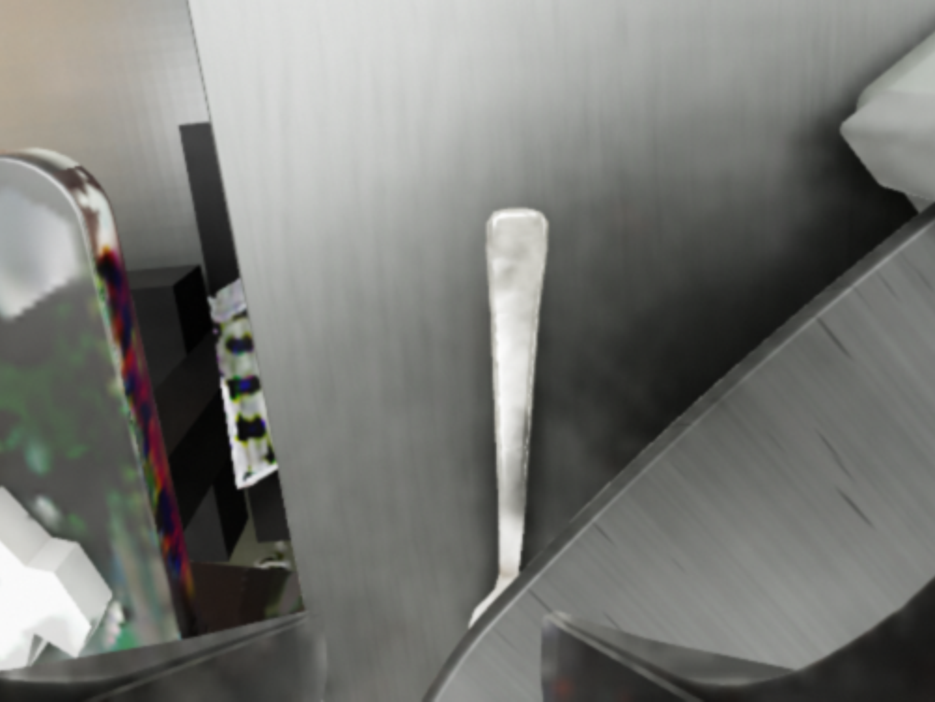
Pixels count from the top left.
Q1. Say whether the silver utensil at (516, 295) is left of the gripper.
A1. No.

Q2. How far ahead of the fingertips is the silver utensil at (516, 295), measured along the gripper's pointing direction, in inches?
A2. Approximately 4.2 inches.

Q3. What's the spacing between the jaw tips and the spot at pixel (771, 605), in inches?
A3. Approximately 3.9 inches.

Q4. how much to nudge the hand left or right for the spot at pixel (644, 32)
Answer in inches.
A4. Right: 2.0 inches.

